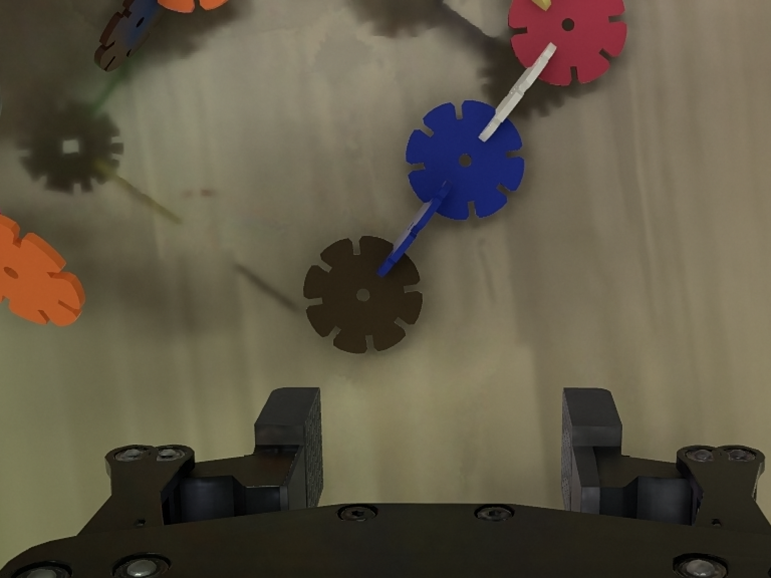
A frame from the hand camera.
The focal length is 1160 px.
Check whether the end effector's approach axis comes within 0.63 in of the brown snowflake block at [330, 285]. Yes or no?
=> no
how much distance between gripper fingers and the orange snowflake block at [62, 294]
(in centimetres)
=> 9.8 cm
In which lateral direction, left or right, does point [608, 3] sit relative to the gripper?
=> right
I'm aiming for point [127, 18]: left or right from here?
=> left
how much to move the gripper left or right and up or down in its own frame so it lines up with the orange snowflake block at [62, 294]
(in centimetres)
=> 8.0 cm to the left / 1.2 cm up
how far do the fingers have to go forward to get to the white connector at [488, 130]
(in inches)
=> 5.1 in
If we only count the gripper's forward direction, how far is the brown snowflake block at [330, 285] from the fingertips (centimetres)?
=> 12.7 cm
